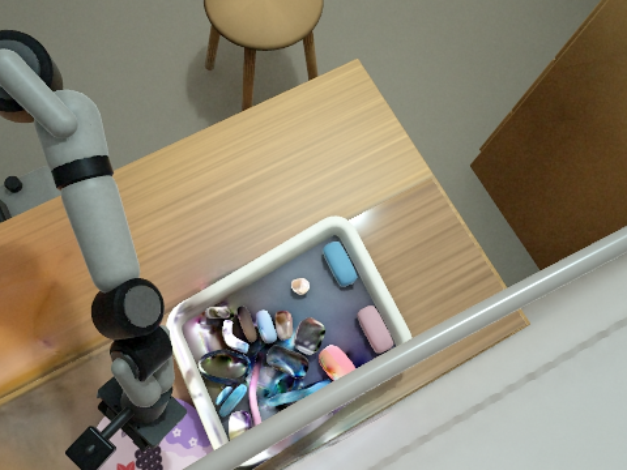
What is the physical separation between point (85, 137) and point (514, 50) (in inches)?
71.93

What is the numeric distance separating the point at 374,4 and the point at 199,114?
73.6 cm

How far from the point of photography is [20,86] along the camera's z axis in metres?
0.60

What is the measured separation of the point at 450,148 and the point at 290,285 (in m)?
1.19

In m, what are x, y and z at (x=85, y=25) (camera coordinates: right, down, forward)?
(-0.767, -0.706, 2.003)

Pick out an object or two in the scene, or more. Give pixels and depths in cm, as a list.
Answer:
- grey wall rail (617, 243): 43.6 cm
- small blue block (336, 257): 95.1 cm

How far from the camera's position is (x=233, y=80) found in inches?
78.35

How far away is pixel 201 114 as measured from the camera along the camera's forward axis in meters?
1.94

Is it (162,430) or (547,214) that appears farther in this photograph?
(547,214)

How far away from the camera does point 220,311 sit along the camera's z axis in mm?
918

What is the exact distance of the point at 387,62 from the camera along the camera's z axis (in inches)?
81.14

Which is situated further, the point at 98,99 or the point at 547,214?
the point at 98,99

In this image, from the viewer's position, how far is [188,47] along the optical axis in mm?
2012

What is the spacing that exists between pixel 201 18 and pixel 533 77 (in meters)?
1.15

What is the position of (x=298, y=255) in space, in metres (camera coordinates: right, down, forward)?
(-0.025, 0.033, 0.990)

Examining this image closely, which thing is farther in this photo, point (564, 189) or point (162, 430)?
point (564, 189)

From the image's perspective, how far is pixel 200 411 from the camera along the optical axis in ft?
2.85

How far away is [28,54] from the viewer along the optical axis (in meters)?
0.62
